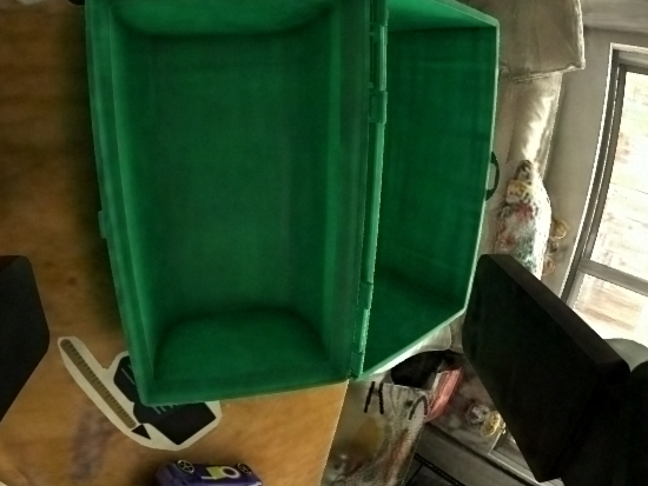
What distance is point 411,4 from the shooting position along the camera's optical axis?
0.125m

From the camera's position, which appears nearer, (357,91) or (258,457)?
(357,91)

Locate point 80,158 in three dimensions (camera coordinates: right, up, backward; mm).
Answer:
(-77, 27, -117)

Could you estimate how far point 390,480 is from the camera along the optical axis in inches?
42.81

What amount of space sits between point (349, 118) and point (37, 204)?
10.1cm

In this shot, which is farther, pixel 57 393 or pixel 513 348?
pixel 57 393

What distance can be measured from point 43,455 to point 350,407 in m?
0.935

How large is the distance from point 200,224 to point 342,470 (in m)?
1.181

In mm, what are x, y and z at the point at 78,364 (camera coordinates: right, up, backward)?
(-92, -47, -135)

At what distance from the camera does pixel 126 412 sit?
15.6 centimetres

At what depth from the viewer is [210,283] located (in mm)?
158

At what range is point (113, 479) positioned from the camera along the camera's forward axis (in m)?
0.161

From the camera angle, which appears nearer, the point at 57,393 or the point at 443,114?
the point at 57,393

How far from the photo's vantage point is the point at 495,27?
0.150 meters

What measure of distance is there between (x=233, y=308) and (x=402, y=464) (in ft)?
3.547

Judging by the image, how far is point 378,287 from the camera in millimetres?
213

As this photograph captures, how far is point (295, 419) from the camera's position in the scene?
0.784ft

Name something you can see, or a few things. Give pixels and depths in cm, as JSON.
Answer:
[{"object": "green box", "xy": [315, 194], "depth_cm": 14.4}]
